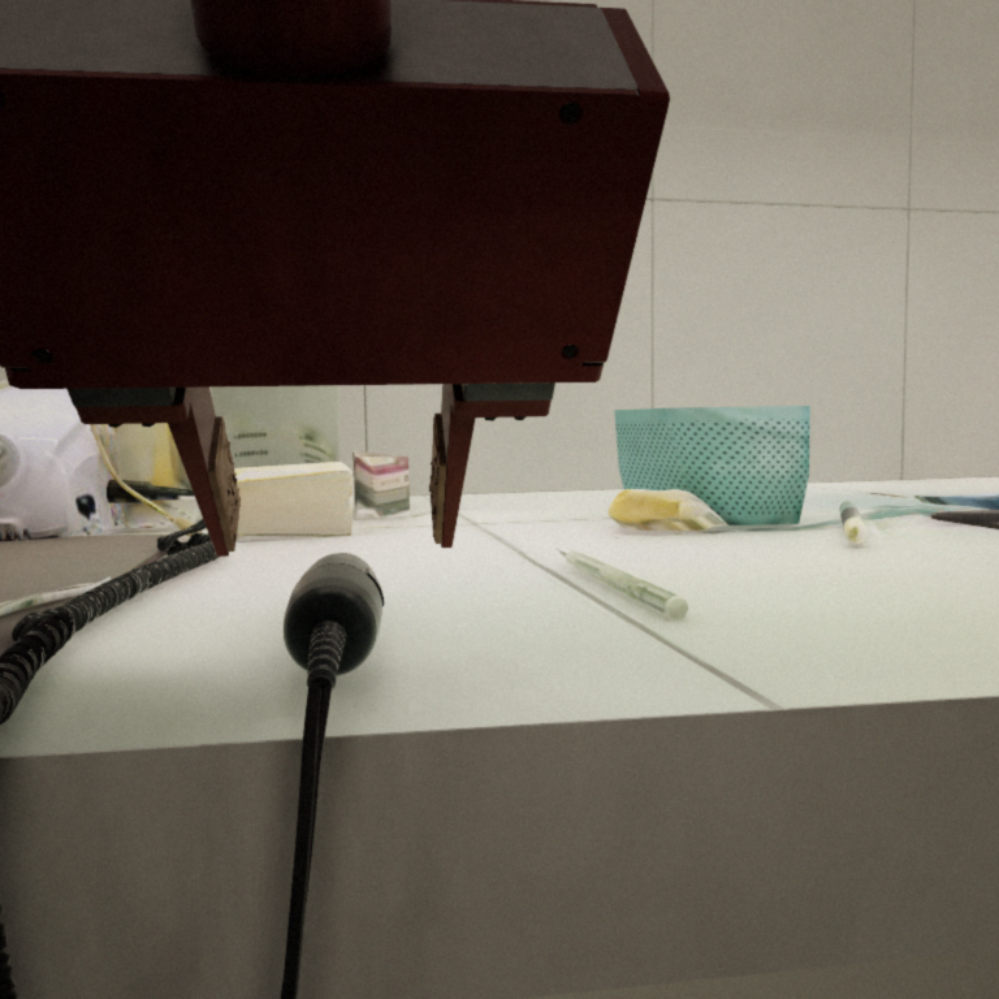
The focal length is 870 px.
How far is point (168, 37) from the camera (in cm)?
16.3
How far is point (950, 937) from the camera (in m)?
0.229
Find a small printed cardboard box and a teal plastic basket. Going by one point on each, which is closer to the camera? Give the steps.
Small printed cardboard box: at (376, 470), depth: about 65.3 cm
Teal plastic basket: at (755, 465), depth: about 57.6 cm
Comparison: 57.6 < 65.3
Answer: teal plastic basket
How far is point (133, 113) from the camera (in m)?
0.156
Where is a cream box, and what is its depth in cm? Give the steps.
Location: (286, 500)
Edge pixels: (293, 464), (293, 537)
Span in the image = 537 - 464 = 73 px
Real span: about 4.8 cm
Depth = focal length * real span / span in the image = 870 * 4.8 / 73 = 57.2 cm
